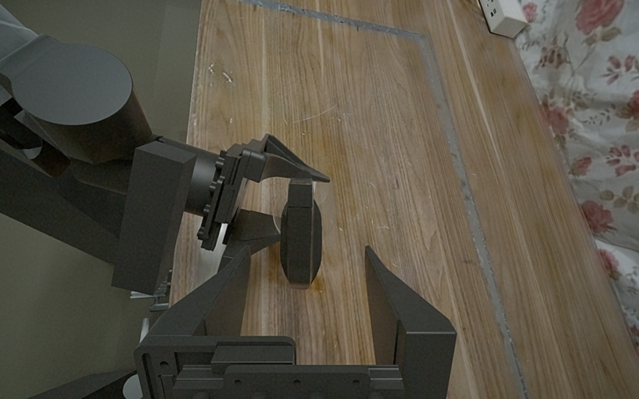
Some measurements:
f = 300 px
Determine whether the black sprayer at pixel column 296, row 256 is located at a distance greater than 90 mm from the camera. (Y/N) Y
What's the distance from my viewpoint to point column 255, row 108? 483 mm
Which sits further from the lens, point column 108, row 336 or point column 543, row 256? Point column 108, row 336
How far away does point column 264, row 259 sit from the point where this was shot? 402 mm
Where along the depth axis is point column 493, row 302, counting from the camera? 471 mm
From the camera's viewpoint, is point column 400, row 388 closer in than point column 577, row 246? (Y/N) Y
